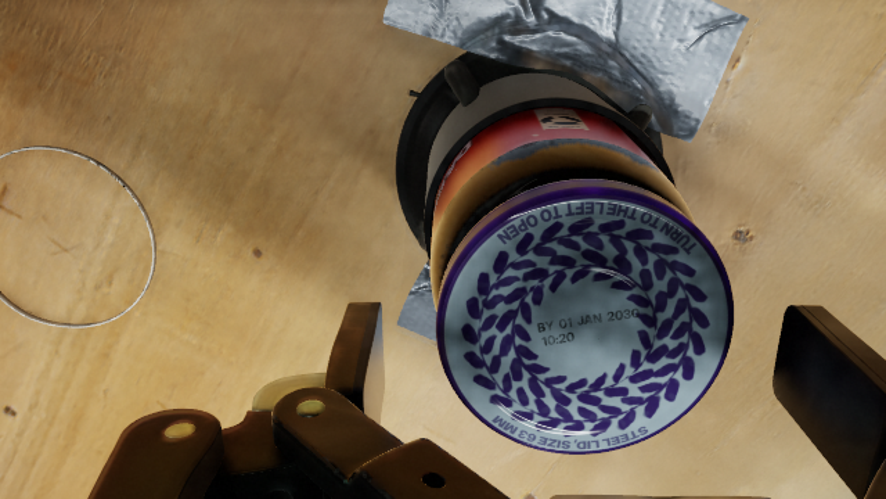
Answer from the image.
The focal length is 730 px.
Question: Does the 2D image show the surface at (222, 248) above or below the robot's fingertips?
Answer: above

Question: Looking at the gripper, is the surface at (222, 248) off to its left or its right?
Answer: left

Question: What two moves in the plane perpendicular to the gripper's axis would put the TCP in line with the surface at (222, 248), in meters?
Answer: 0.121 m left, 0.034 m down

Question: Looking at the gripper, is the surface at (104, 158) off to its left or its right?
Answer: left

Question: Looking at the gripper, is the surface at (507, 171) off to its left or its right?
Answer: left

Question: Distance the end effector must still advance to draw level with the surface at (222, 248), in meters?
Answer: roughly 0.130 m

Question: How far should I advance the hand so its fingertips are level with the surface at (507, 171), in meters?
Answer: roughly 0.017 m

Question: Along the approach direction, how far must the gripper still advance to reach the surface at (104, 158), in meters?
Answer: roughly 0.131 m

